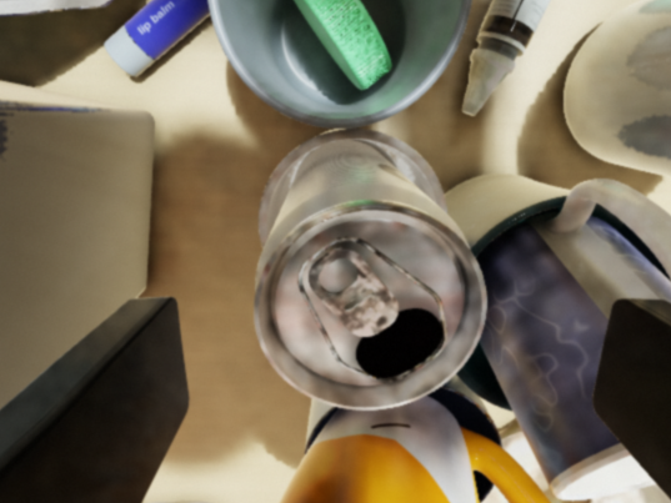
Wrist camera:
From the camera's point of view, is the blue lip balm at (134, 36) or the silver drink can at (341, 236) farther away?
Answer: the blue lip balm
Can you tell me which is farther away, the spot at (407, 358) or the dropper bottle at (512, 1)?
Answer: the dropper bottle at (512, 1)
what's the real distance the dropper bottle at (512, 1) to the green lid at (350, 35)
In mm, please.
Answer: 90mm
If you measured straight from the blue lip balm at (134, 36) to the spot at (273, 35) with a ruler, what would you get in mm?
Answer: 68mm
